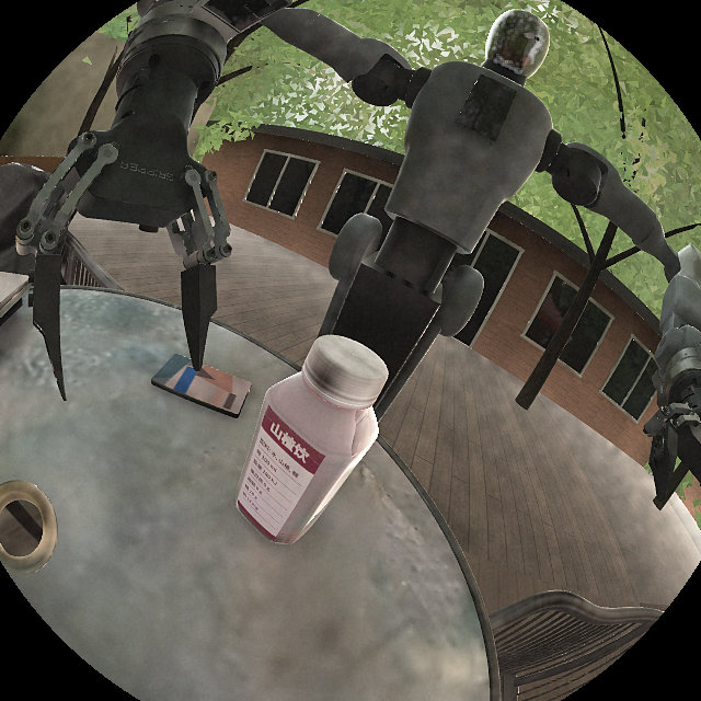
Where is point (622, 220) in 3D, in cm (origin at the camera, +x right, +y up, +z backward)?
(53.2, 25.4, -32.2)

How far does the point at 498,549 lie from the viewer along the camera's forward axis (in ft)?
3.521

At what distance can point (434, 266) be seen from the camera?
1.438 ft

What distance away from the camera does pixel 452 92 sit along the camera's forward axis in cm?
30.4

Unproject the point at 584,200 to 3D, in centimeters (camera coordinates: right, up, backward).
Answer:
(45.0, 28.8, -35.4)

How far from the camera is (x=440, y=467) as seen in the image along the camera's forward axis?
1.561 meters

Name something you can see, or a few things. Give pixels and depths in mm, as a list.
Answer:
- juice bottle (295, 445): 135 mm
- chair (547, 598): 196 mm

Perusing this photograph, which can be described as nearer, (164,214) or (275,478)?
(164,214)

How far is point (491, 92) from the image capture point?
28.4 centimetres

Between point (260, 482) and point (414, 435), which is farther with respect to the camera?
point (414, 435)

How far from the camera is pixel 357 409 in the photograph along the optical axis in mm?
133

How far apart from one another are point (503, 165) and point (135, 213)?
47.0 centimetres

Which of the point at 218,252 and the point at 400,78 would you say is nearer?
the point at 218,252

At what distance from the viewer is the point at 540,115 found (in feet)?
0.937

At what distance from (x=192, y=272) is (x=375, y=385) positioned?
0.384ft

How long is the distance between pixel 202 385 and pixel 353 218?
0.366 metres

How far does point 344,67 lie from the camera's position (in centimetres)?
33.4

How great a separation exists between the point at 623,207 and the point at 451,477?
159.6 cm
